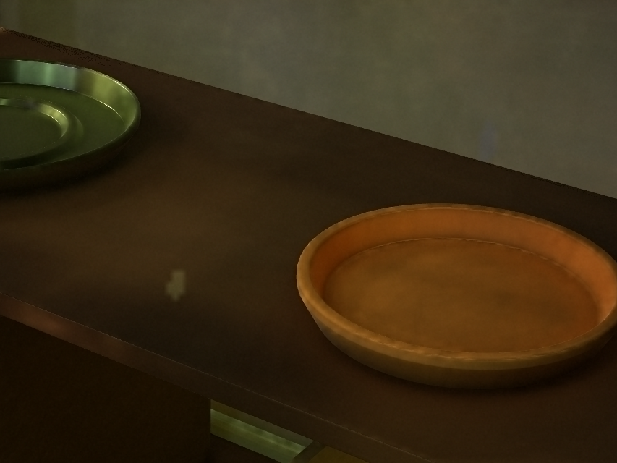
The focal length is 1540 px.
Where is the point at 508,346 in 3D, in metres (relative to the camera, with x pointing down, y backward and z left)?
(0.060, -0.799, -0.104)

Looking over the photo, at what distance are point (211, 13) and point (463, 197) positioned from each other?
261mm

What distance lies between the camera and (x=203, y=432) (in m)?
1.213

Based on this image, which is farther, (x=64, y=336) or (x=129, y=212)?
(x=129, y=212)

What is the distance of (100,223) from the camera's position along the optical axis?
93.2 centimetres

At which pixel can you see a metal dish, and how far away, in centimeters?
(1,135), 103.7 centimeters

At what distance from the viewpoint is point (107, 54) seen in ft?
3.924

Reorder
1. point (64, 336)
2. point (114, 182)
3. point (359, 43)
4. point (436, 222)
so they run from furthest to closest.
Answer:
1. point (359, 43)
2. point (114, 182)
3. point (436, 222)
4. point (64, 336)

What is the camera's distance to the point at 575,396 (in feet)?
2.534

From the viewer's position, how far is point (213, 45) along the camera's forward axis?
1133 mm

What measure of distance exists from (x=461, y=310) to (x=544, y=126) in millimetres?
215

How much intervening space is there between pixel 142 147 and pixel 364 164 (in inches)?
5.93

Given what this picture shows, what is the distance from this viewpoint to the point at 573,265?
34.40 inches

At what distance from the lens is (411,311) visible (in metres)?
0.829

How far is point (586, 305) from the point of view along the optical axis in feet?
2.758

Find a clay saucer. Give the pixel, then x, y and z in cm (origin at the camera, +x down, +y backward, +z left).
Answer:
(537, 299), at (3.7, -84.6, -12.6)

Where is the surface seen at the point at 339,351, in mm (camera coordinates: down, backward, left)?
(63, -805, -16)

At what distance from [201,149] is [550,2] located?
251mm

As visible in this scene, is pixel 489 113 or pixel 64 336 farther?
pixel 489 113
